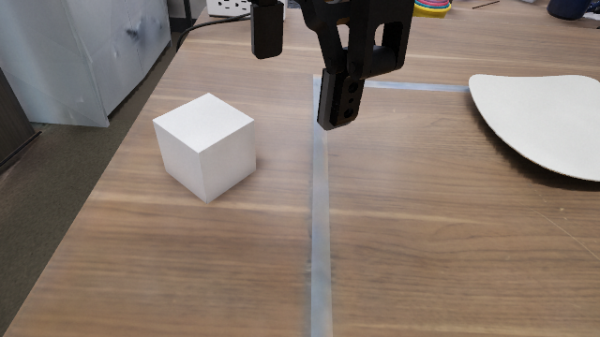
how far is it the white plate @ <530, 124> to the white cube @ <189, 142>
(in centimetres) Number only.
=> 42.1
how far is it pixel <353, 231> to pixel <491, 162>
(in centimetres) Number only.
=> 19.9
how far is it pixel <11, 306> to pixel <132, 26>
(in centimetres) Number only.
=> 138.2
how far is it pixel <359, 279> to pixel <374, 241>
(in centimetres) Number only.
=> 4.3
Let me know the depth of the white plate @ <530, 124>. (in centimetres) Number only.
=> 47.4
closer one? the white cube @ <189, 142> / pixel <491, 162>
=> white cube @ <189, 142>
